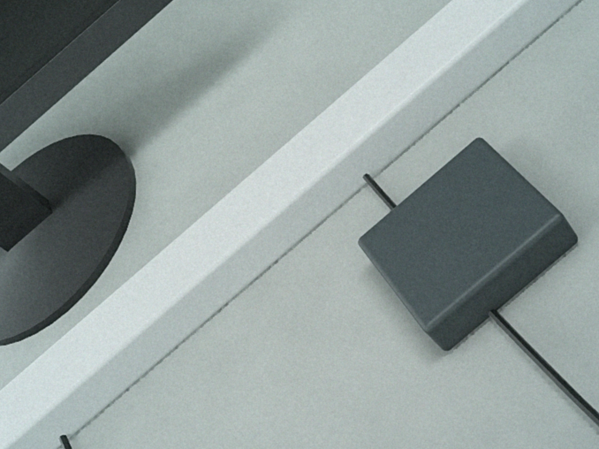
Prompt: Depth check: is the surface at 301,382 in front of the surface at 550,406 from the camera's point of view?
A: Yes
B: No
Response: B

Prompt: Depth check: is the surface at 367,50 in front of the surface at 445,346 from the camera's point of view?
A: No
B: Yes
Response: A

Prompt: Where along the depth axis is the surface at 354,267, counting from the camera?
A: 64.9 centimetres
B: 141.6 centimetres
C: 29.8 centimetres
Response: A

Prompt: How far off is the surface at 154,335 from whoever took this picture?
A: 68.2 centimetres
B: 35.4 centimetres
C: 18.4 centimetres
D: 9.6 centimetres
Response: A

Prompt: What's the camera depth reading for the surface at 396,60?
A: 68.0 centimetres
B: 114.8 centimetres
C: 40.3 centimetres
D: 193.8 centimetres
Response: A

